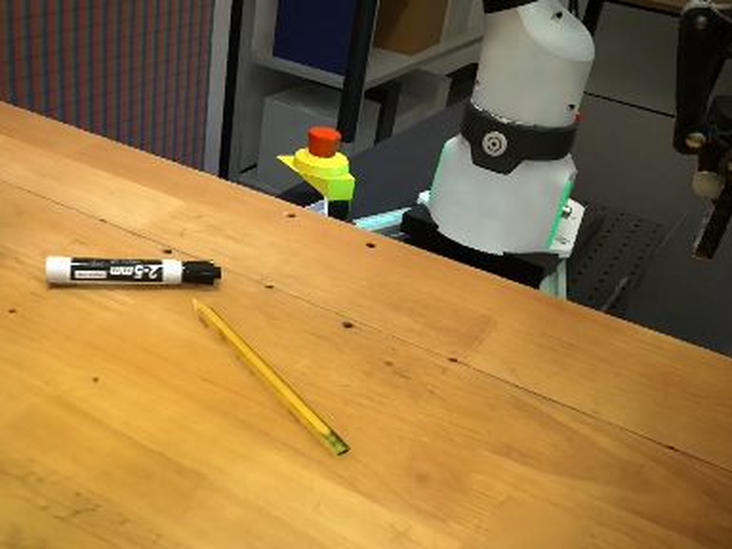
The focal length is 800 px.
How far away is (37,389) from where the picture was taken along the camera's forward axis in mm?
449

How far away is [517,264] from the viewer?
85.5 centimetres

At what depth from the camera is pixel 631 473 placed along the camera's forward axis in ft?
1.561

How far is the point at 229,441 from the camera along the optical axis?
0.440 meters

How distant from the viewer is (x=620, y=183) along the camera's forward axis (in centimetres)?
128.1

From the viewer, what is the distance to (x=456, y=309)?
60.8cm

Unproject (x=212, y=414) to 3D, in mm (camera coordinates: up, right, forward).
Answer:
(-81, -89, 457)

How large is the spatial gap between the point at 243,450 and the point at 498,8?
1.743 ft

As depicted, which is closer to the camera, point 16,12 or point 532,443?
point 532,443

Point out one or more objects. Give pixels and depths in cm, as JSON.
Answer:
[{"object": "yellow pencil", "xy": [307, 418], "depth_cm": 46.2}, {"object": "emergency stop button", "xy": [317, 170], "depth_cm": 97.0}]

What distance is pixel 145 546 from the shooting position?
36.8 centimetres

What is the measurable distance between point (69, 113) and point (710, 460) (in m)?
1.354

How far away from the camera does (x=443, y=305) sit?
2.001 feet

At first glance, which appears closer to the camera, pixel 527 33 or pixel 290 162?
pixel 527 33

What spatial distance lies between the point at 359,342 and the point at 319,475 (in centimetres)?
13.5

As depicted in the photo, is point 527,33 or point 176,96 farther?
point 176,96

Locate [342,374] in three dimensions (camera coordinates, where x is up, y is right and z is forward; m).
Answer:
(-0.064, -0.015, 0.512)

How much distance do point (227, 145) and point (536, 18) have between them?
137.4 centimetres
